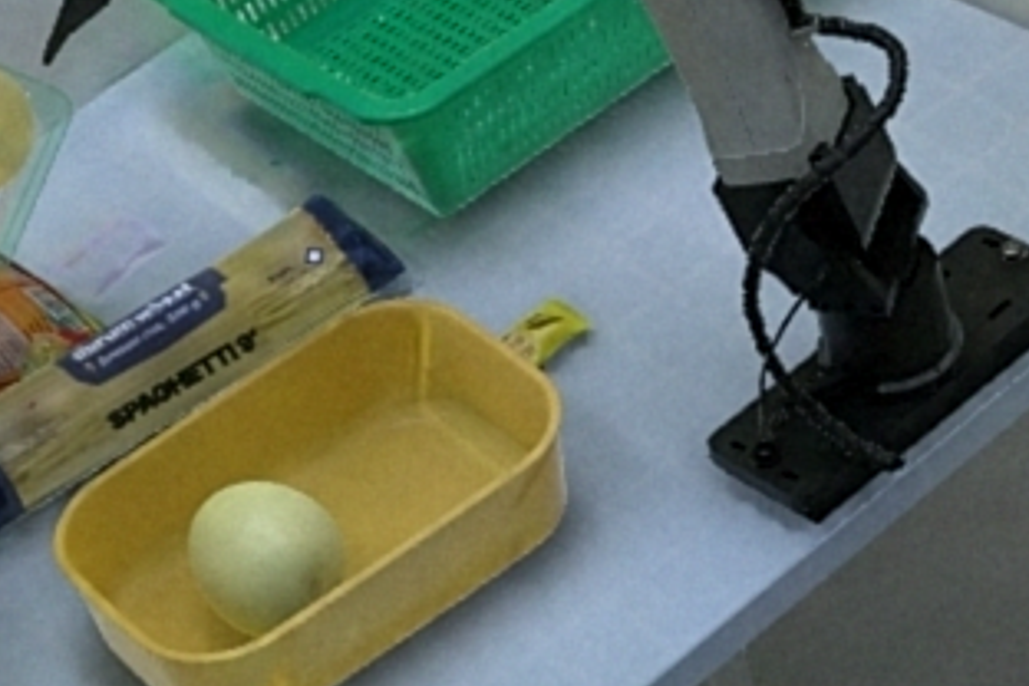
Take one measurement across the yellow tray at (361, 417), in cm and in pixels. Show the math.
True span ≈ 24.8 cm
Edge pixels: (115, 649), (534, 364)
Span in pixels = √((534 - 115)² + (649 - 364)²) = 507 px
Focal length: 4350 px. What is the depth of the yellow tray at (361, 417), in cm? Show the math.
Distance = focal length × true span / span in pixels = 4350 × 24.8 / 507 = 212.8 cm
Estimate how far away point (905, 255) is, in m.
2.076
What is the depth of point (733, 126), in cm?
203.5
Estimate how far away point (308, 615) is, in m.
2.026
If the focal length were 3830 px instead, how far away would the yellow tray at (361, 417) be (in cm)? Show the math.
Distance = focal length × true span / span in pixels = 3830 × 24.8 / 507 = 187.3 cm
